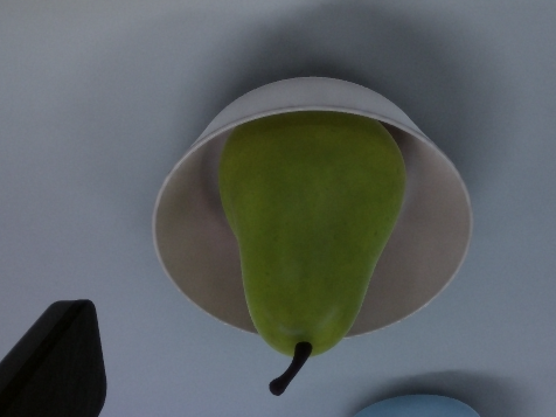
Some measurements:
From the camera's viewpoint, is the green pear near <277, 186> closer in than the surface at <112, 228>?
Yes

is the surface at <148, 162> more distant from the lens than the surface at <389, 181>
Yes

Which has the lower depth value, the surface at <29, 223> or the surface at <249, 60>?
surface at <249, 60>

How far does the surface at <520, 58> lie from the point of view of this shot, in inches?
8.1

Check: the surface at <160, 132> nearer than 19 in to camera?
Yes

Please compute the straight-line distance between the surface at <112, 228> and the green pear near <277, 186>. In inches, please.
4.8

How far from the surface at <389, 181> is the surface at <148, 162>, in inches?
4.3

